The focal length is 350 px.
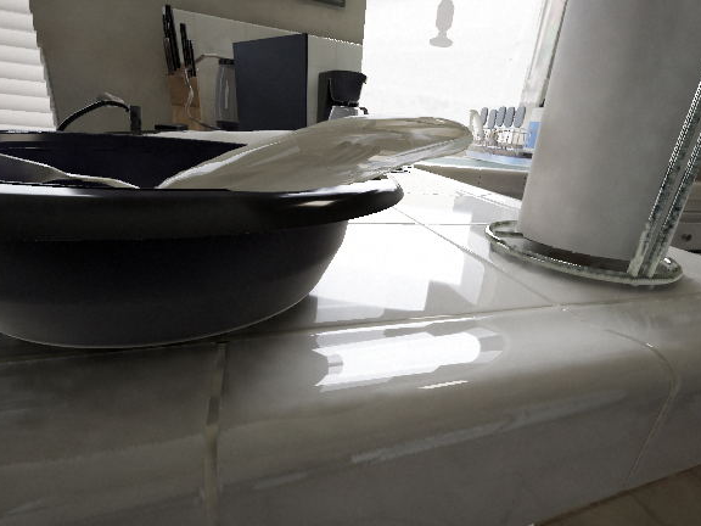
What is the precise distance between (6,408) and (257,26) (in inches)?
54.68

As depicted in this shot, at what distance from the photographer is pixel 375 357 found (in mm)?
116

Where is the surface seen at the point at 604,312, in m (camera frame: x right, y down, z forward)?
(0.125, 0.024, 0.164)

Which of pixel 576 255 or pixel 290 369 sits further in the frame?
pixel 576 255

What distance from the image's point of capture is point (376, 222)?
295 millimetres

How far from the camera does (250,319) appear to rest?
0.407ft

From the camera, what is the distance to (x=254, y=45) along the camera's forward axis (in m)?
0.857

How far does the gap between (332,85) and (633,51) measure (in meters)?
1.116

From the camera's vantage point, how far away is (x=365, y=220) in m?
0.296

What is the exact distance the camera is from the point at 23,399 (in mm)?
92

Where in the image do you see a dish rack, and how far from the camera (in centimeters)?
[500, 116], 127.7 centimeters

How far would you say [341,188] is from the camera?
4.25 inches

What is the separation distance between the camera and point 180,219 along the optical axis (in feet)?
0.239

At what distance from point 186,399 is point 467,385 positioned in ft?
0.249

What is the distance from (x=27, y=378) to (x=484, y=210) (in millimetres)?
387

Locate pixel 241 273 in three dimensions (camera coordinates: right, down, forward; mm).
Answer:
(-31, 3, 106)

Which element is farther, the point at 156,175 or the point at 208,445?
the point at 156,175
